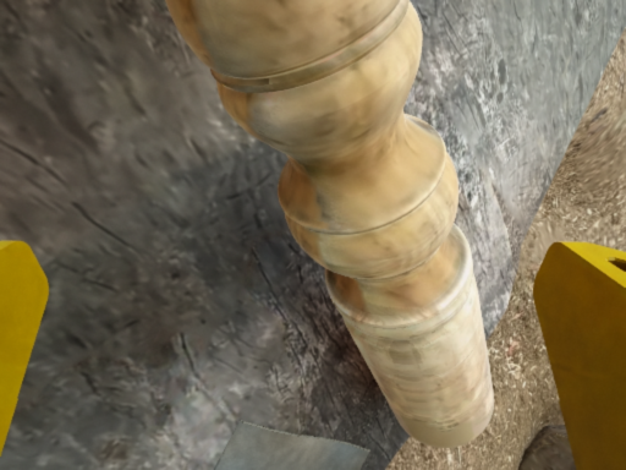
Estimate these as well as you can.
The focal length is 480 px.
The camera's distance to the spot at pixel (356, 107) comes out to 0.149 m.
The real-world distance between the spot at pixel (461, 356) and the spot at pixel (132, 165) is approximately 0.201 m.
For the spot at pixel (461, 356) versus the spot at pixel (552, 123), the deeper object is the spot at pixel (552, 123).
